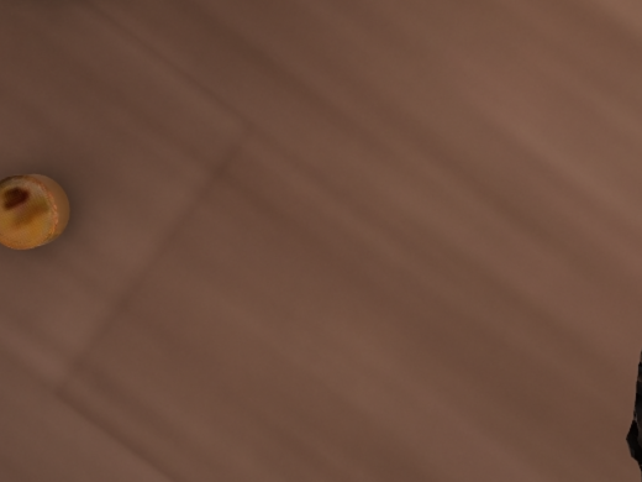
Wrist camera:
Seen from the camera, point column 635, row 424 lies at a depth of 0.095 m.
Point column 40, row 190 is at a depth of 0.335 m.
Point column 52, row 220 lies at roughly 0.336 m from the camera.
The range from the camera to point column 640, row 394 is 0.094 m.
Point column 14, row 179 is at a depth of 0.334 m.
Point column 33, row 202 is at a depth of 0.335 m.
